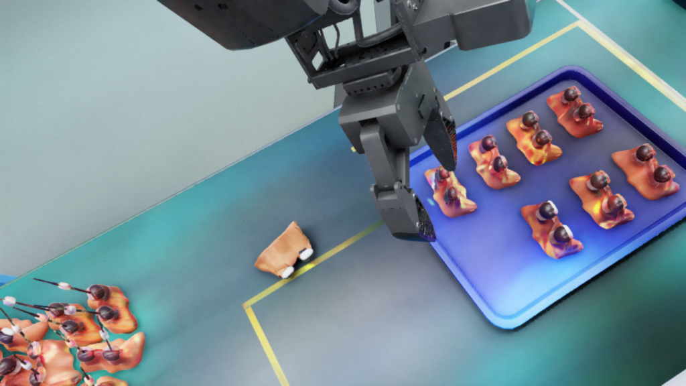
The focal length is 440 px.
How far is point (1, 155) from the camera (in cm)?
177.0
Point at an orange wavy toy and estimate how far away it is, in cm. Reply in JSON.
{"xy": [110, 296], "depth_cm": 56.8}
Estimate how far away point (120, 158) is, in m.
1.675
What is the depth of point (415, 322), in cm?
52.0
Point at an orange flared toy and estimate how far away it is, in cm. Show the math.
Location: (279, 263)
Endpoints: (270, 272), (305, 236)
Span in the image = √((305 - 270)² + (272 - 236)²) = 50 px
True span ≈ 6.2 cm
Depth = focal length · true span / span in the image = 440 · 6.2 / 50 = 54.6 cm
